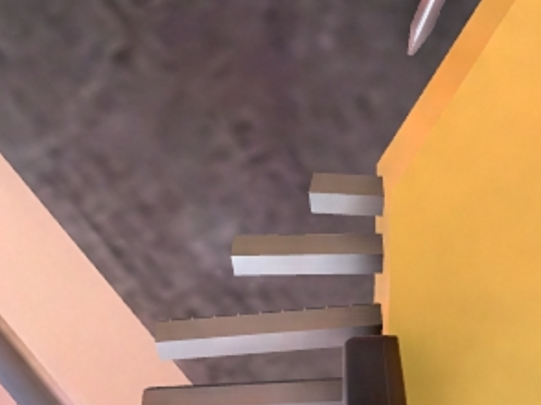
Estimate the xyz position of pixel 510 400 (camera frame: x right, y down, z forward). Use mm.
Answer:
(31, 25, 163)

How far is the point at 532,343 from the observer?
0.160 m

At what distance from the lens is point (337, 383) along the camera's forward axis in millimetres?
172

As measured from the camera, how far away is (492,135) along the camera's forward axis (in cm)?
15.3

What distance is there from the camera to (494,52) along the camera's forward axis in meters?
0.150

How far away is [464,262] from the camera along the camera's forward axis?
0.517 ft

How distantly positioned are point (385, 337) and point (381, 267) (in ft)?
0.033

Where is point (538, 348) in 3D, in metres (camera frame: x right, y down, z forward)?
(0.034, 0.018, 0.160)

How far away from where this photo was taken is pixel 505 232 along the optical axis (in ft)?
0.513

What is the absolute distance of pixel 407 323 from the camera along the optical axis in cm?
16.0

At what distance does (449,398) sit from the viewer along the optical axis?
16.3cm

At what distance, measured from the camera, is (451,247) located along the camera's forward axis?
15.7 centimetres

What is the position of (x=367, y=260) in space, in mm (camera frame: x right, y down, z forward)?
(12, 7, 166)
